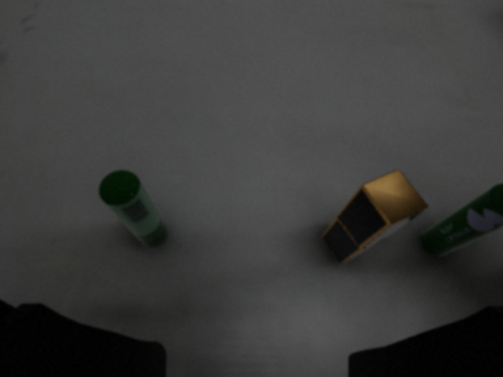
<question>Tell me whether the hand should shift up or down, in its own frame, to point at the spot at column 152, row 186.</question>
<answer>Up</answer>
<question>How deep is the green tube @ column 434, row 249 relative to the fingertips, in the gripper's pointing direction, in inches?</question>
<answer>4.2 inches</answer>
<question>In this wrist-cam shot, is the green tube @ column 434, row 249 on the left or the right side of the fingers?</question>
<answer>Right</answer>
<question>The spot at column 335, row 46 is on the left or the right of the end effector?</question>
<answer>Right</answer>
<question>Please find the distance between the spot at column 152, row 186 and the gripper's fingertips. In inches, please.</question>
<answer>6.2 inches</answer>
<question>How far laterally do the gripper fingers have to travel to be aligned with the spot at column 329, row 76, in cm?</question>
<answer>Right: 7.1 centimeters</answer>
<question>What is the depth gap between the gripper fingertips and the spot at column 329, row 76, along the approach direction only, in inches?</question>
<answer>8.3 inches</answer>
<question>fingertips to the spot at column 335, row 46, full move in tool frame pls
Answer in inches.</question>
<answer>Right: 3.3 inches, up: 6.4 inches, forward: 9.3 inches</answer>
